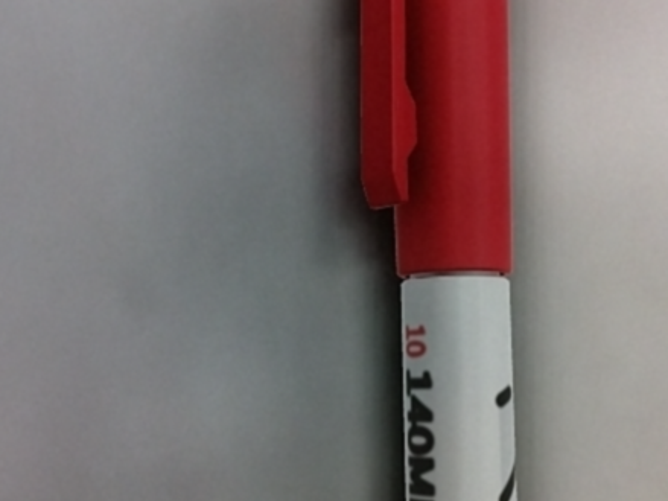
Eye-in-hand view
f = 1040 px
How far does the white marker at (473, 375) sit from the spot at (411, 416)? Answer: 0.7 centimeters
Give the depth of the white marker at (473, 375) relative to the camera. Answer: 9.1 centimeters
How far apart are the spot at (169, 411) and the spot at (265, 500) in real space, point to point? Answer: 1.3 centimeters
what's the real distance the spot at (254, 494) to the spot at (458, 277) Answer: 3.0 centimeters
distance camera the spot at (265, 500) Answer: 10.2 centimeters
